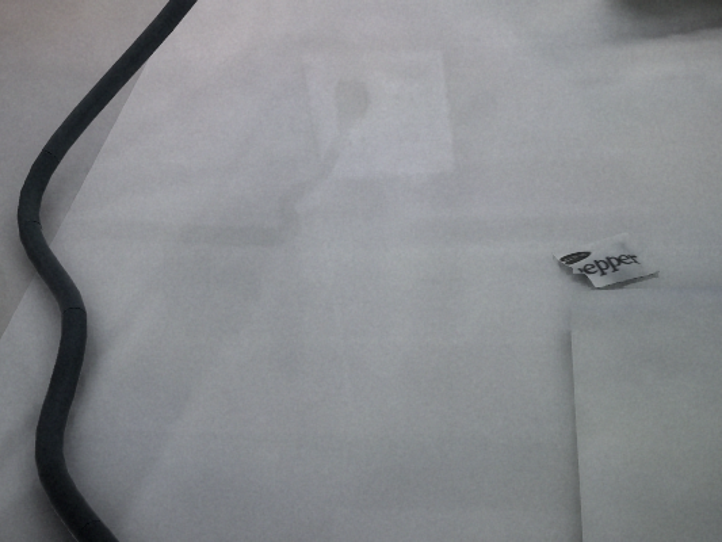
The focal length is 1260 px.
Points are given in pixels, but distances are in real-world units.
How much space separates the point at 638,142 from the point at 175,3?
19.2cm

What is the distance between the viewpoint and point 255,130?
1.755 feet

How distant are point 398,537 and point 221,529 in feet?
0.165

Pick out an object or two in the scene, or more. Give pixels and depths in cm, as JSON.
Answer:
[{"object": "small pepper packet", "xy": [622, 263], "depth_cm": 42.7}, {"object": "power cord", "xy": [57, 148], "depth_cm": 49.5}]

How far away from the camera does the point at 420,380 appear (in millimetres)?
395

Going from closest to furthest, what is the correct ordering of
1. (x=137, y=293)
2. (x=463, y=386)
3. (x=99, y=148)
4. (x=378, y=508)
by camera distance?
(x=378, y=508)
(x=463, y=386)
(x=137, y=293)
(x=99, y=148)

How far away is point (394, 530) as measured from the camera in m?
0.346

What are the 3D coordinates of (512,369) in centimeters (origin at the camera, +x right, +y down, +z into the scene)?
(4.8, 3.1, 39.5)

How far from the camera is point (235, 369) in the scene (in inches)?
16.10

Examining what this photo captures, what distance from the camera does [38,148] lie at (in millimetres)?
543

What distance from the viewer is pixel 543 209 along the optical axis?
18.28 inches

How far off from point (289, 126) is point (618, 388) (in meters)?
0.213

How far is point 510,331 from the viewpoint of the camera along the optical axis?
41.0 cm

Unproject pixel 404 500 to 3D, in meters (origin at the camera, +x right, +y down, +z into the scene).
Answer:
(0.012, 0.065, 0.355)

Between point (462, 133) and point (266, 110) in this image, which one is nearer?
point (462, 133)

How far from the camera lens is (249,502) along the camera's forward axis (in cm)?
36.1

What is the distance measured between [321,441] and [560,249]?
120mm

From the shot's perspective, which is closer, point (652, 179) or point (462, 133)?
point (652, 179)
